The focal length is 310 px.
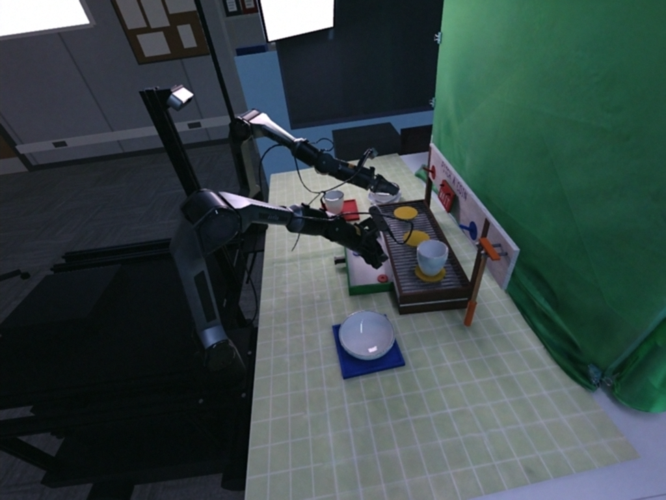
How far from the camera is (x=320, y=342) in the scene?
0.752m

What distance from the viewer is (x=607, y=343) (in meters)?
0.552

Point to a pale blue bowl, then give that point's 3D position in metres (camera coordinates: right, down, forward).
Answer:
[374, 331], at (0.101, 0.197, 0.741)

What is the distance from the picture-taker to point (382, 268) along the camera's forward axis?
918 millimetres

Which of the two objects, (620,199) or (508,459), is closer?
(620,199)

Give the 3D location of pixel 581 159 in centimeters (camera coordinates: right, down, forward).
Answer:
(45.0, -16.3, 55.6)

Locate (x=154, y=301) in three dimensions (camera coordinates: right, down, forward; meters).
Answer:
(-0.572, 0.166, 0.986)

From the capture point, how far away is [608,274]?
0.531 m

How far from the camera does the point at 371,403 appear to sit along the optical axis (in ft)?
2.052

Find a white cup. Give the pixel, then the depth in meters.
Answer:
[431,264], 0.737 meters

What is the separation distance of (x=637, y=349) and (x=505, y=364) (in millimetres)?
214

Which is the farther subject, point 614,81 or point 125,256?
point 125,256

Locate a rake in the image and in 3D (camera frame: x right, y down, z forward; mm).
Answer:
(466, 323), at (307, 168, 706)

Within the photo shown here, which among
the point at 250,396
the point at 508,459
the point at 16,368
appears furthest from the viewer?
the point at 16,368

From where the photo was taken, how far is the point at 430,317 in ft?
2.537

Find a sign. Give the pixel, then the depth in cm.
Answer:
(449, 202), 79.1 cm

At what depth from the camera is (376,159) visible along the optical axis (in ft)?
5.080

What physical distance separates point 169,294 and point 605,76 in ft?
3.856

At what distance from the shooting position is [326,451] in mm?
568

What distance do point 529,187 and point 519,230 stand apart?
0.107 meters

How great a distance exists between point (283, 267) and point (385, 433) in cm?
55.6
